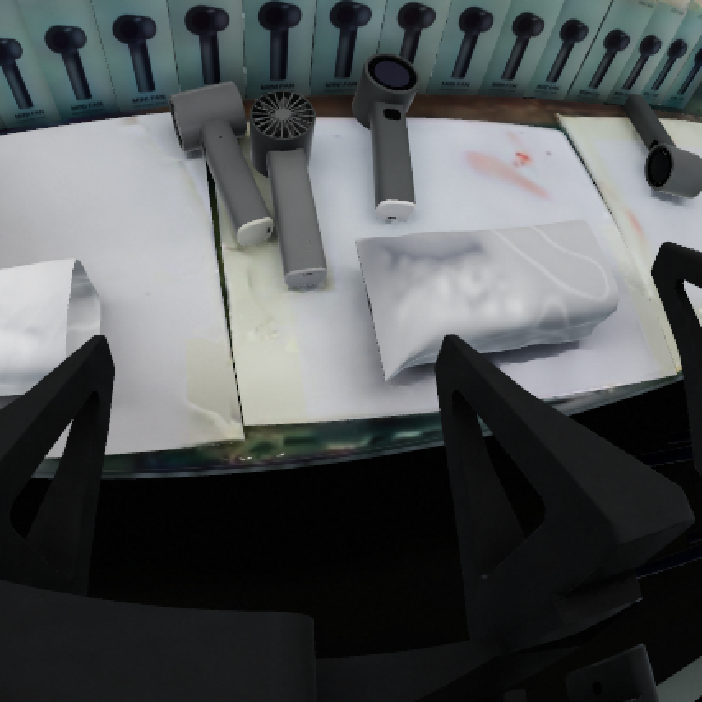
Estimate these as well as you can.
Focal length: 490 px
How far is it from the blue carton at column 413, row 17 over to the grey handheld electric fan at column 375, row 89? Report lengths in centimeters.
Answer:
10.0 centimetres.
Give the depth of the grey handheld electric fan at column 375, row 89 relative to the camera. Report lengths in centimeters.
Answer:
40.3 centimetres.
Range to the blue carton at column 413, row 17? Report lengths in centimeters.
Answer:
40.7 centimetres.
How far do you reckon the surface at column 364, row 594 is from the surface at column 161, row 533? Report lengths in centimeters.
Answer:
44.6 centimetres.
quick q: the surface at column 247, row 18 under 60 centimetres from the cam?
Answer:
Yes.
